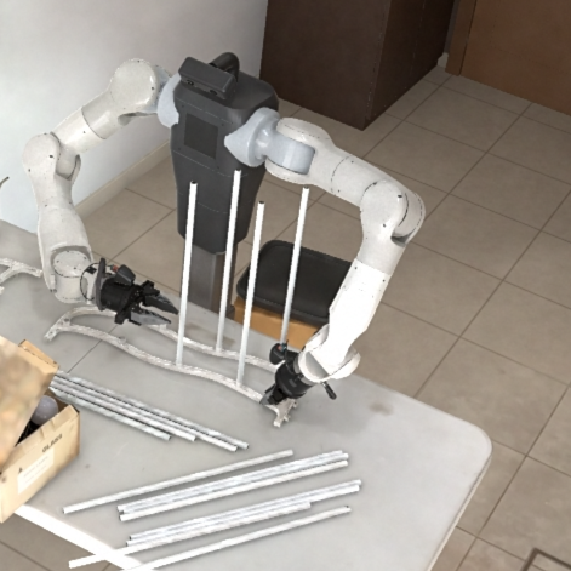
> In this photo, does the loose white pole seen at [240, 517] lie less than 3 m from the point the shot was taken from?
yes
> Distance of the loose white pole seen at [240, 517] relative to the spot at [20, 489]? Round it.
0.4 m
> How far away does the spot at [553, 363] sit from the point where this was shot? Round it.
4.1 m
> Say which is more distant from the camera: the spot at [20, 489] or the spot at [355, 404].
the spot at [355, 404]
> Estimate depth: the white side support seen at [66, 326]. Round it.
2.9 m
> From where this photo was taken, how far away is the spot at [183, 106]? Round it.
2.7 m
> hey which is further back, the spot at [303, 300] or the spot at [449, 518]
the spot at [303, 300]
